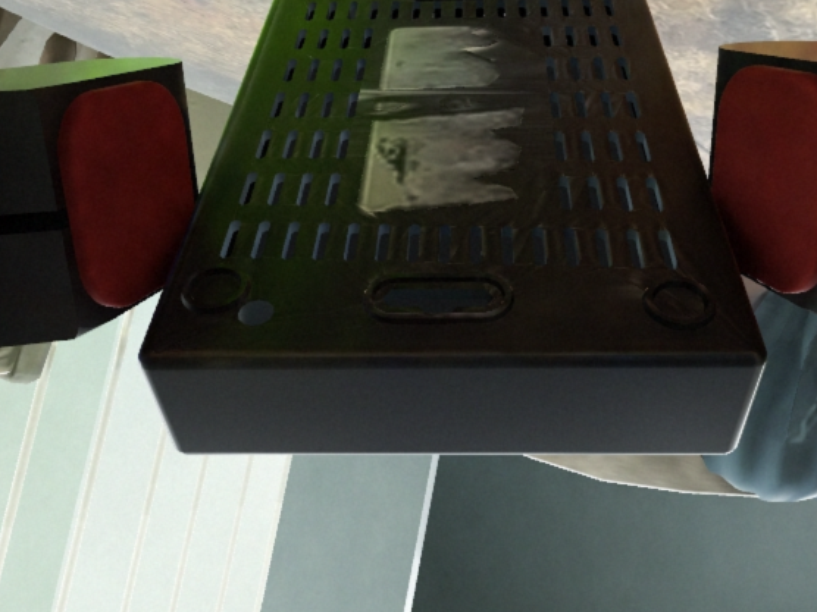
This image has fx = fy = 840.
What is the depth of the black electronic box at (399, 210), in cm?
14.9
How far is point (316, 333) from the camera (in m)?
0.128
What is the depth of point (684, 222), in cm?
14.4
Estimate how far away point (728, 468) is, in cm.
93.5
